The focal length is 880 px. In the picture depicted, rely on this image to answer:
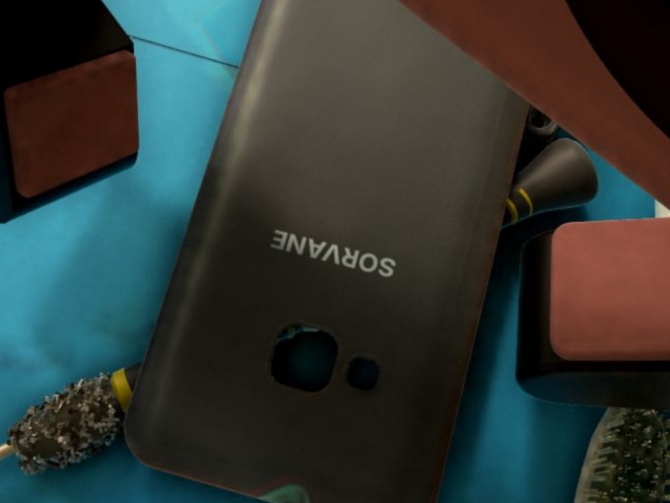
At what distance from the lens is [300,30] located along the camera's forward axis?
16.5cm

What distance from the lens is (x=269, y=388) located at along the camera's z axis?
0.487ft

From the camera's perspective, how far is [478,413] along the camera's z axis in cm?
16.2

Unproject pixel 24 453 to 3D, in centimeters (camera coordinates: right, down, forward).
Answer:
(-5.4, 3.5, 15.4)

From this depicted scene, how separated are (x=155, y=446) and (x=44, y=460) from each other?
2.5 cm

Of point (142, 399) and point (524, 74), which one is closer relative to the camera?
point (524, 74)

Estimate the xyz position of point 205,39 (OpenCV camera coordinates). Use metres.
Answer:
(-0.027, -0.044, 0.182)

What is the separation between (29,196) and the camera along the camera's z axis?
0.140 m

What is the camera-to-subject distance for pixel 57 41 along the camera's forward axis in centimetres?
13.9

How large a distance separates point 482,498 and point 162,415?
0.059 meters

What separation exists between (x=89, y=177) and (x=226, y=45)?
0.046m

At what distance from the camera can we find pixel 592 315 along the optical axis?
127mm

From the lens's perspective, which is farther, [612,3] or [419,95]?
[419,95]

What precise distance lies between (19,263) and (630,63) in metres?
0.163

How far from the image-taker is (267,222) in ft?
0.510

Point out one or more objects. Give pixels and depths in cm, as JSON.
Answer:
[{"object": "black phone back cover", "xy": [357, 179], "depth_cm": 15.7}, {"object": "toothbrush", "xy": [609, 490], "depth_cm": 14.8}, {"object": "screwdriver", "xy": [41, 434], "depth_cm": 15.2}]

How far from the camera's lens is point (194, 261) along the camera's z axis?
0.154 meters
